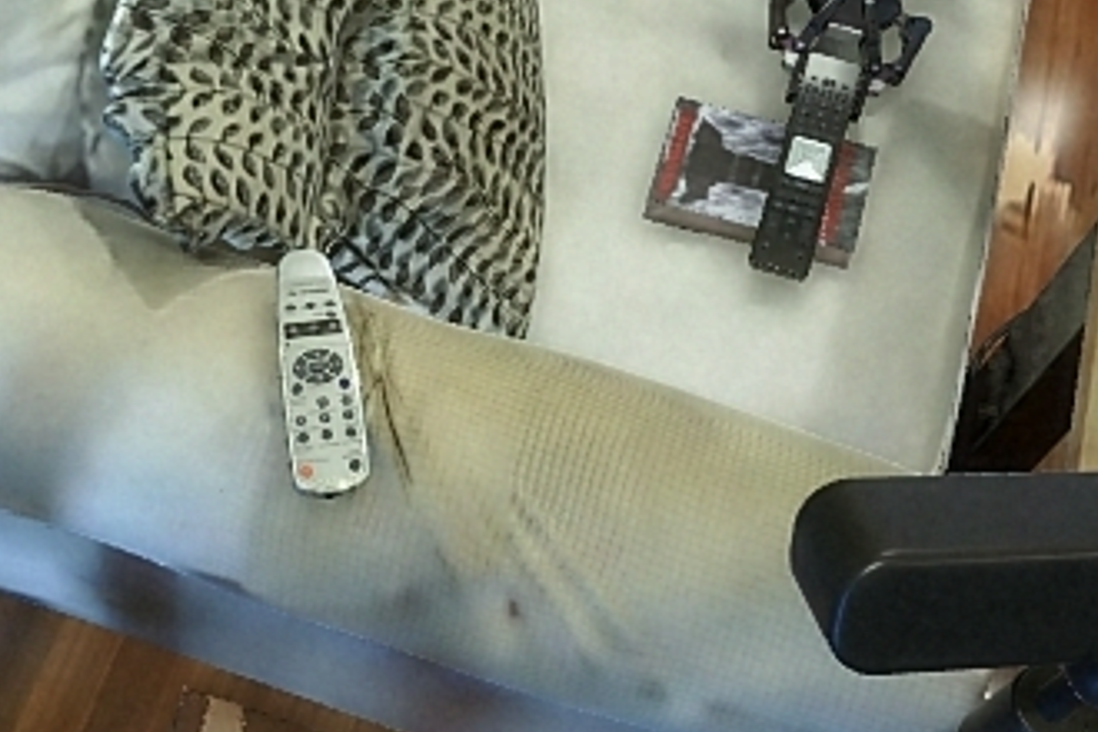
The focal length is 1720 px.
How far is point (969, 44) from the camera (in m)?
1.578
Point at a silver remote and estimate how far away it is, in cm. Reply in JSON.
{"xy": [337, 424], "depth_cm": 102.6}
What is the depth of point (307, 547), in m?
1.037
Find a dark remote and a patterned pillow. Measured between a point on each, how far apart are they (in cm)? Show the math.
Dark remote: at (810, 161), depth ≈ 137.8 cm
Patterned pillow: at (410, 31), depth ≈ 127.6 cm
Gap in the image plane ≈ 31.6 cm
Depth gap = 137.8 - 127.6 = 10.2 cm
Distance = sqrt(gap in the image plane^2 + depth gap^2) = sqrt(31.6^2 + 10.2^2) = 33.2 cm
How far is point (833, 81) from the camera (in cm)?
140.2
